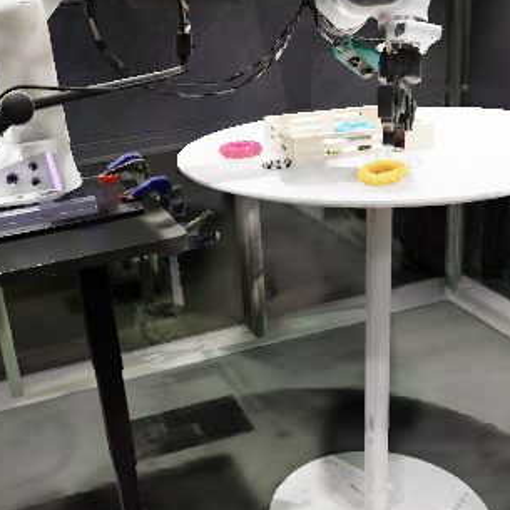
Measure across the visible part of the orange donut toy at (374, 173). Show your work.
Real size ~ 8.5 cm
Edge pixels: (357, 173), (407, 173)
Apparent size = 407 - 357 = 50 px
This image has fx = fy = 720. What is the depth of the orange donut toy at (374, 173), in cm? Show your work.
Distance = focal length * real size / apparent size = 720 * 8.5 / 50 = 122.4 cm
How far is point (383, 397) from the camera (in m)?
1.808
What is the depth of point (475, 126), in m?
1.683
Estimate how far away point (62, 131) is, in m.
1.353
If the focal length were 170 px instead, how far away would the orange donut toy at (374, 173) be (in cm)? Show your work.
Distance = focal length * real size / apparent size = 170 * 8.5 / 50 = 28.9 cm
